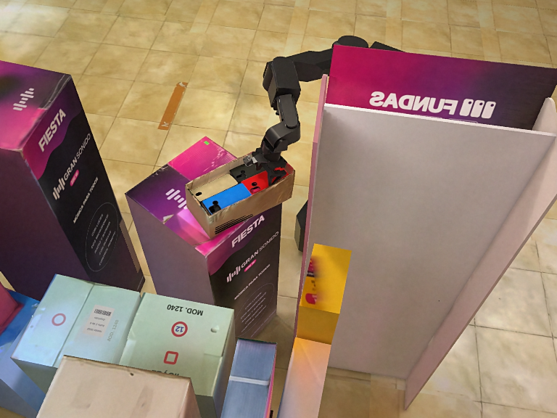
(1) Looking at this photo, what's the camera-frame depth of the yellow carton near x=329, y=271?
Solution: Approx. 4.6 ft
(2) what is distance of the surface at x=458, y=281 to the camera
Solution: Approx. 5.9 ft
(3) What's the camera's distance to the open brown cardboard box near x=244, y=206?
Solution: Approx. 5.9 ft
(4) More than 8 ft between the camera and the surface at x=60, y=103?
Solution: No
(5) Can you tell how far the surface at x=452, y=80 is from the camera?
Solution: Approx. 4.5 ft
